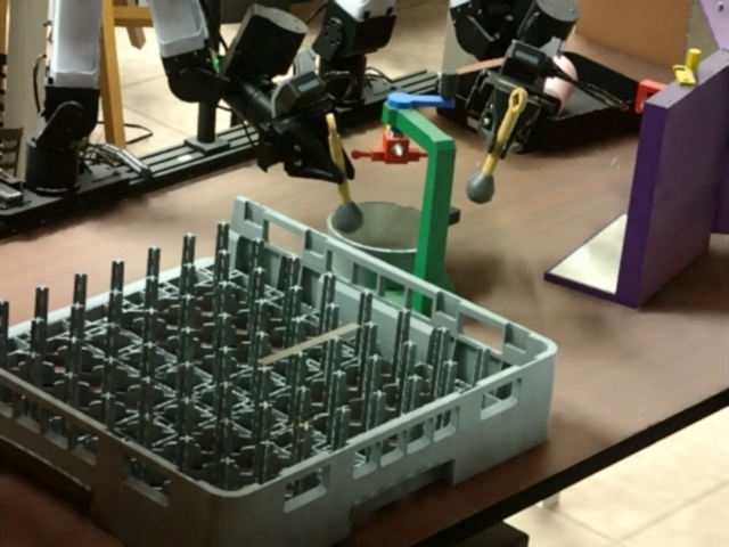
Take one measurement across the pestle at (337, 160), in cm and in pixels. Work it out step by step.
Physical size ~ 14.3 cm
Edge pixels: (328, 115), (352, 233)
Size in the image = sqrt((352 - 328)**2 + (233 - 115)**2) = 120 px
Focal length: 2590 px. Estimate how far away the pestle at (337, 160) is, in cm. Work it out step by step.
Distance = focal length * physical size / size in the image = 2590 * 14.3 / 120 = 308.6 cm
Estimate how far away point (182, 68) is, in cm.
295.4
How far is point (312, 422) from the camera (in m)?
2.609
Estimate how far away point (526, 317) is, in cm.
292.0
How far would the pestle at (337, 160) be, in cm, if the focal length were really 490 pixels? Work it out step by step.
Distance = focal length * physical size / size in the image = 490 * 14.3 / 120 = 58.4 cm
